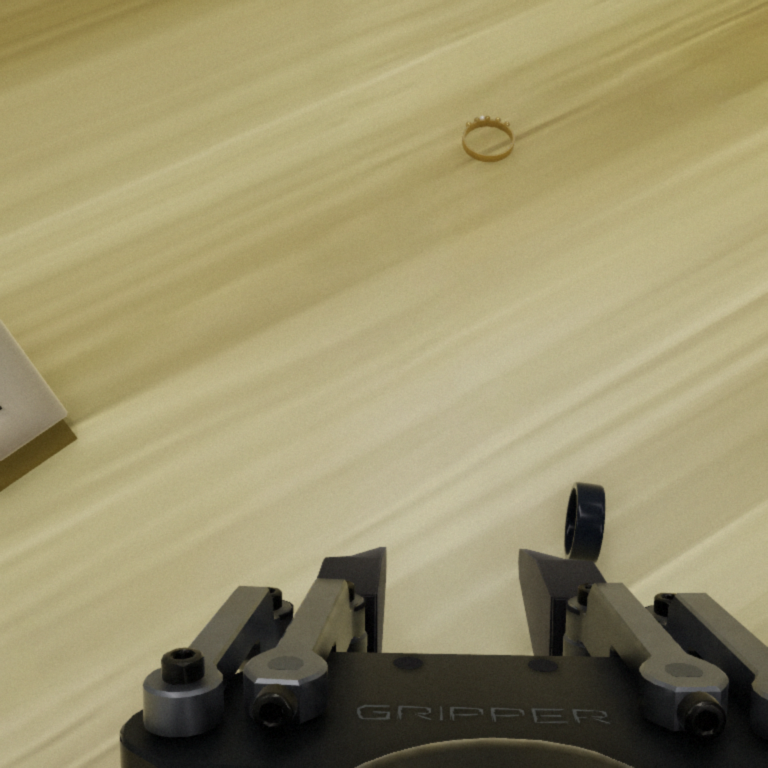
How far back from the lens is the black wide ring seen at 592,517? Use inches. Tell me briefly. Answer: The depth is 10.1 inches.
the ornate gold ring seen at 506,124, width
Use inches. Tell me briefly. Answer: Somewhere near 0.8 inches.
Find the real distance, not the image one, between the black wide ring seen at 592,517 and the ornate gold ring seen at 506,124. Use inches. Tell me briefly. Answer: approx 6.9 inches
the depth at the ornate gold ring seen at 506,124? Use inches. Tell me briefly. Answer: It's roughly 14.3 inches from the lens.
